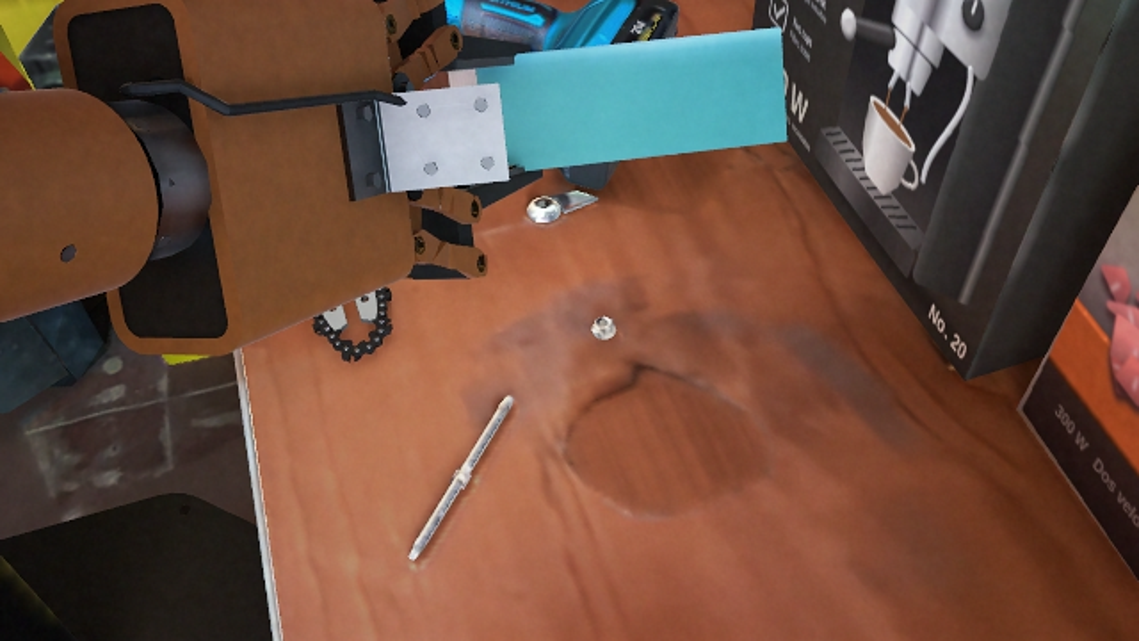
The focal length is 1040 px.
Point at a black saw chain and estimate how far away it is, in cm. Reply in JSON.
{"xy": [335, 335], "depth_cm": 54.7}
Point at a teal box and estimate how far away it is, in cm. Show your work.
Pixel: (710, 68)
Edges: (613, 44), (626, 159)
Size in pixels = √((626 − 613)² + (159 − 44)²) = 116 px
True size ≈ 4.5 cm
Depth = focal length × true size / size in pixels = 1040 × 4.5 / 116 = 40.3 cm
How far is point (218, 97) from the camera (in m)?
0.234
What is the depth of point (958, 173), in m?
0.479
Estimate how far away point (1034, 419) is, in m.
0.494
